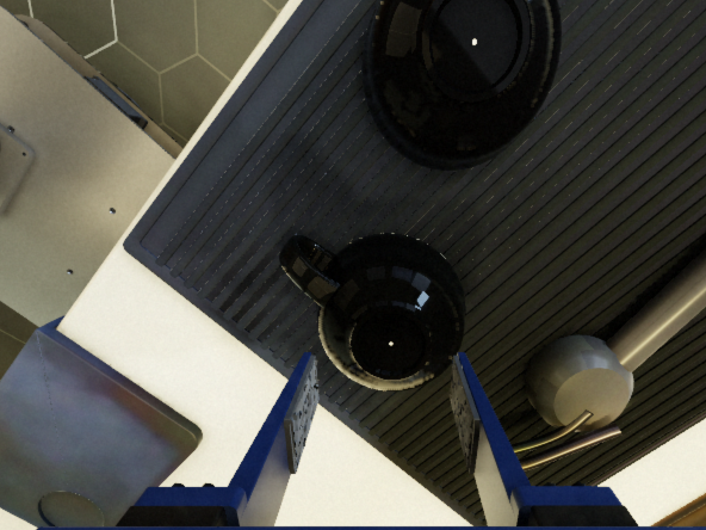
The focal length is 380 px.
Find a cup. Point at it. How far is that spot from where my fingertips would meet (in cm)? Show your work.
Where the fingertips would meet: at (384, 378), depth ≈ 18.6 cm
Cup: at (397, 334), depth ≈ 21.3 cm
Forward = object depth - fingertip depth = 21.3 - 18.6 = 2.7 cm
Right of the fingertips ≈ 0.7 cm
Down from the fingertips ≈ -2.0 cm
Distance = √(forward² + right² + down²) = √(2.7² + 0.7² + (-2.0)²) = 3.4 cm
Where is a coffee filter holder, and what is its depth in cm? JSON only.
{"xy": [586, 367], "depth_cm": 25.8}
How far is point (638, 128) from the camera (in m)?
0.231
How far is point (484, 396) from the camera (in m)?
0.147
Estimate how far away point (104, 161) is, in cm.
72.5
